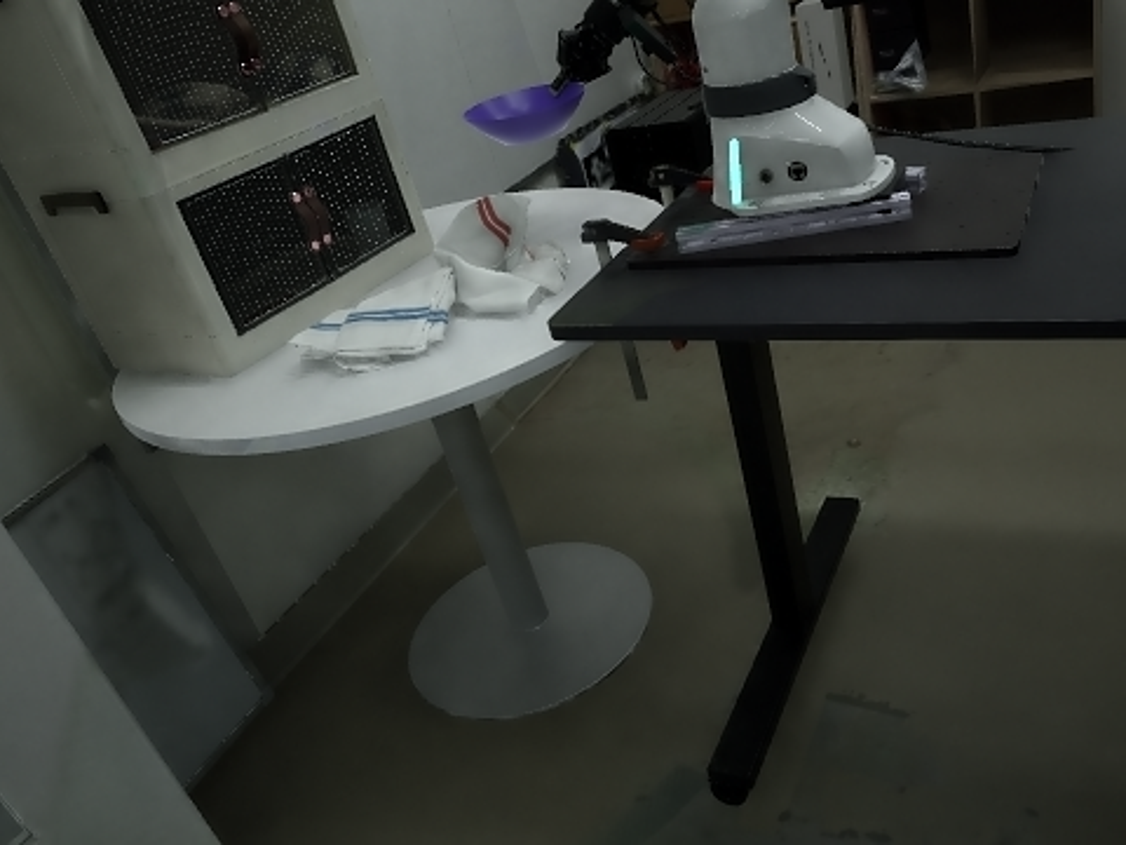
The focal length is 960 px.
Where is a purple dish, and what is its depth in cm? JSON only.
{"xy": [521, 123], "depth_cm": 147.1}
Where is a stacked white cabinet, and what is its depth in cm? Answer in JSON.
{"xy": [285, 233], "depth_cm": 144.9}
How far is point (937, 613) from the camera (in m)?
1.738
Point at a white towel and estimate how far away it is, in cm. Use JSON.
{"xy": [388, 320], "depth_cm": 135.1}
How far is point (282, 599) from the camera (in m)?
1.961
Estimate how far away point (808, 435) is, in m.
2.345
